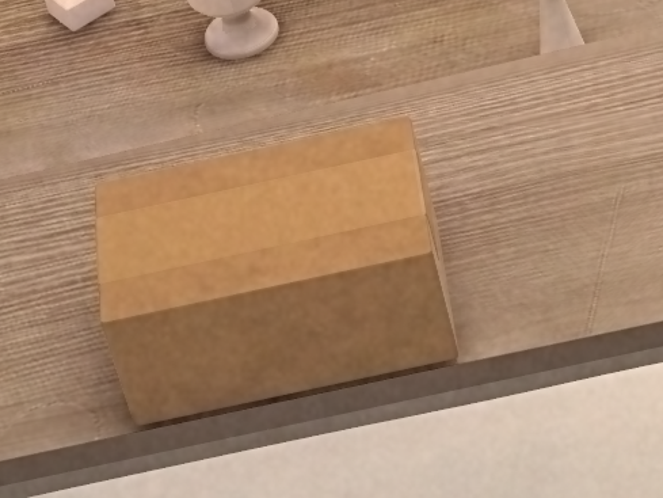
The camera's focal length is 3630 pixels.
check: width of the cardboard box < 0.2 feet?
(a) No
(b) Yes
(a) No
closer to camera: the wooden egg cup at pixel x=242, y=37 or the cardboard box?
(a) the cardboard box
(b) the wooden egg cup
(a) the cardboard box
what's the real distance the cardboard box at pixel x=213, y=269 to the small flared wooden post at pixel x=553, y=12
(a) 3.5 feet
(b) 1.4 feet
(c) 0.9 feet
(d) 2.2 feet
(b) 1.4 feet
